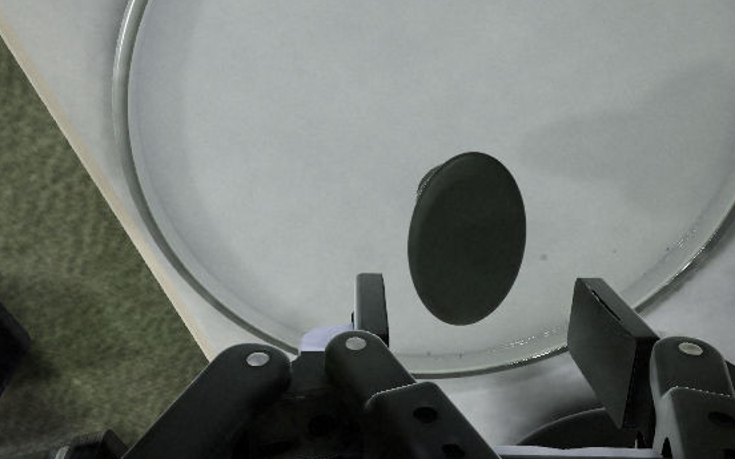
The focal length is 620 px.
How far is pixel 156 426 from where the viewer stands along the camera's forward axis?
9.5cm

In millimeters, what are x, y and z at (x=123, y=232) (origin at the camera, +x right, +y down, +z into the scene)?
(-321, 4, 815)

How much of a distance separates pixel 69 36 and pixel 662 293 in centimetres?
24.9

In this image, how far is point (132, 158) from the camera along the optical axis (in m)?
0.22

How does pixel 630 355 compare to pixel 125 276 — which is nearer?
pixel 630 355

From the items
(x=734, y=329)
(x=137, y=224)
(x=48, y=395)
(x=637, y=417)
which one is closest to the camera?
(x=637, y=417)

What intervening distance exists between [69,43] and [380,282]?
0.462ft

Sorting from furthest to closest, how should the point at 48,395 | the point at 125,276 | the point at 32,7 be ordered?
the point at 48,395 → the point at 125,276 → the point at 32,7

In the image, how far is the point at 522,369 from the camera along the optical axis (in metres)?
0.31

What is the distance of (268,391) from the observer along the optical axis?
0.354 ft

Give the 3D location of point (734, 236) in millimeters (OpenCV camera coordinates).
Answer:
(153, 3, 263)

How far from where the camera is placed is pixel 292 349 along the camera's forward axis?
0.28 metres

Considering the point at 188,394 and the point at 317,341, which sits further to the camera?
the point at 317,341

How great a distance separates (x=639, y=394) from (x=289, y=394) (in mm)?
74

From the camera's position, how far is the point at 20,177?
764 millimetres

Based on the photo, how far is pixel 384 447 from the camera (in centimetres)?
9.4

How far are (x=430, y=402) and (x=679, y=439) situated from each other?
0.04m

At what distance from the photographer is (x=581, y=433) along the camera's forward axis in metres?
0.31

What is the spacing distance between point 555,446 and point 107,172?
24.4 cm

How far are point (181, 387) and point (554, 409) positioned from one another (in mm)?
795

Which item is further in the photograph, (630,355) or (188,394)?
(630,355)

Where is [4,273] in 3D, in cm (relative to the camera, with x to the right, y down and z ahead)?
(-50.1, 6.1, 85.4)

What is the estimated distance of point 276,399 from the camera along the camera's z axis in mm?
110
